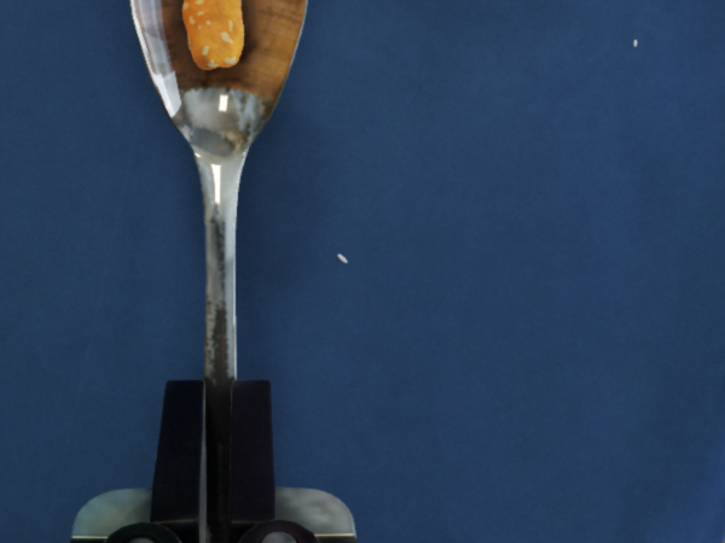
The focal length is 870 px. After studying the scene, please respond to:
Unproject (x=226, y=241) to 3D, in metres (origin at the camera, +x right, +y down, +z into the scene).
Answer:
(-0.025, -0.005, 0.155)

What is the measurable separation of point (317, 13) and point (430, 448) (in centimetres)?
10.7

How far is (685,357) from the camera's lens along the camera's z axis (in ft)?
0.72

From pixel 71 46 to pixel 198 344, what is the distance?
7.7 centimetres

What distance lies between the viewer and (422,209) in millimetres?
210

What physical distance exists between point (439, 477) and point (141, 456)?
0.07 metres

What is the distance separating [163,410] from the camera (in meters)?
0.14

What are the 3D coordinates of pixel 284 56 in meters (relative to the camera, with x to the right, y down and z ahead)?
(-0.015, -0.040, 0.160)

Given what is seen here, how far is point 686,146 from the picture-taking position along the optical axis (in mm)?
219

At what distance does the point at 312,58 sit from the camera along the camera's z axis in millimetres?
206

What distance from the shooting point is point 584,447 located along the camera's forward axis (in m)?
0.22

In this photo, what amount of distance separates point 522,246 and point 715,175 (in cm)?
5.0

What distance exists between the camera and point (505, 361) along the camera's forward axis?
0.701 ft

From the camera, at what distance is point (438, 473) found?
0.21 m

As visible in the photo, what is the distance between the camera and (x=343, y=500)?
8.21 inches

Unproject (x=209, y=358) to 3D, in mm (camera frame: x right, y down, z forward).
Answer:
(-28, 16, 155)
